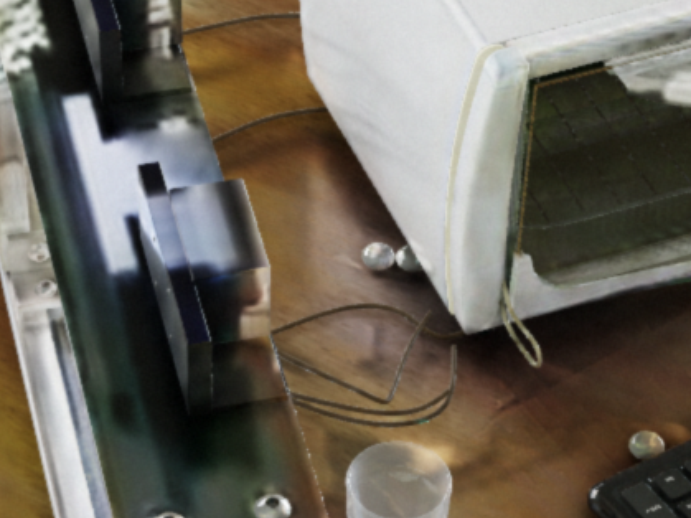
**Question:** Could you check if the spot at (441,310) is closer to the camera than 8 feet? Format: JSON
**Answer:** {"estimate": true}

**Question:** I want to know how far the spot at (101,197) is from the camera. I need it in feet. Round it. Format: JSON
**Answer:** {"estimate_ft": 4}

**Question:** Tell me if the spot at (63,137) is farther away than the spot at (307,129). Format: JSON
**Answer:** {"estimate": false}

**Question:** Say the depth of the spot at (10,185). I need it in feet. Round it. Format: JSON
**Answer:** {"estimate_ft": 5}

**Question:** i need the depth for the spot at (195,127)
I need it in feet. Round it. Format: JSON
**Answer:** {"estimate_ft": 4}

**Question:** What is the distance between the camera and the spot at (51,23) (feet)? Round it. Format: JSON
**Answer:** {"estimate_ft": 4}

